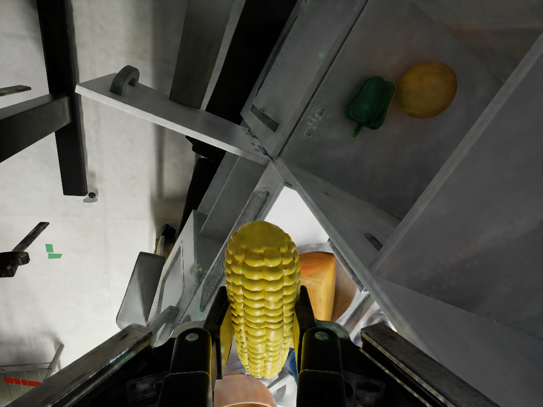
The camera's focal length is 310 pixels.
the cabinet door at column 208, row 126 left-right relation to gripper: Left
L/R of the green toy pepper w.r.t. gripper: Right
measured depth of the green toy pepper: 0.376 meters
